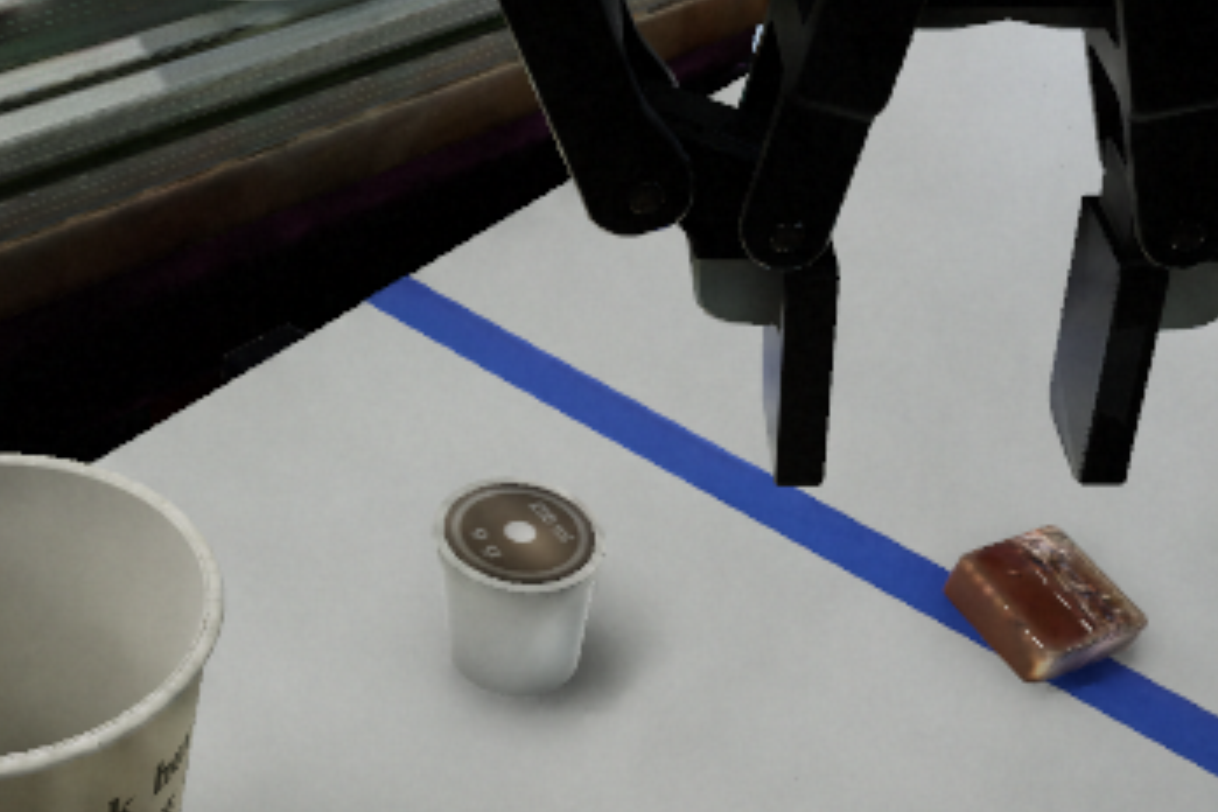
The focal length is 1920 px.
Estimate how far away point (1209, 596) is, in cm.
61.3
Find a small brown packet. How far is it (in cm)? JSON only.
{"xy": [1020, 582], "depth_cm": 57.8}
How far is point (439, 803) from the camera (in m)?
0.49
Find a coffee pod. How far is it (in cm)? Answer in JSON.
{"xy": [523, 575], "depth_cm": 49.9}
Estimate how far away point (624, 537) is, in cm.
58.8
